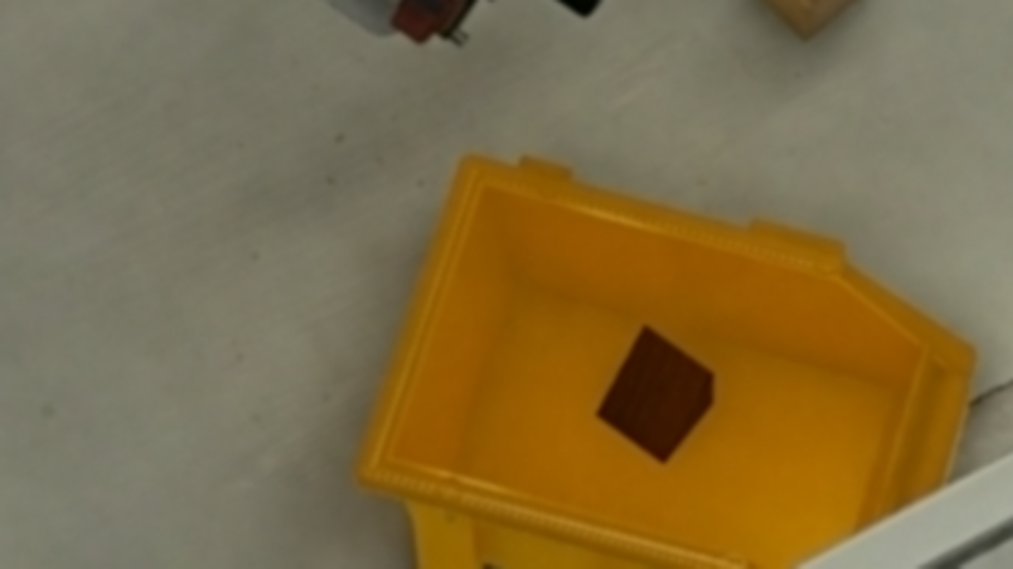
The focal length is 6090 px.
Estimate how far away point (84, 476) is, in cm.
203.0
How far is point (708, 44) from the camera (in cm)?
211.3
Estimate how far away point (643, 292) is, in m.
2.04
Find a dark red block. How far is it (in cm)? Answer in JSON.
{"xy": [639, 393], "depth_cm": 203.5}
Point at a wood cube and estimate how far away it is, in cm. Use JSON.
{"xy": [796, 15], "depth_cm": 210.1}
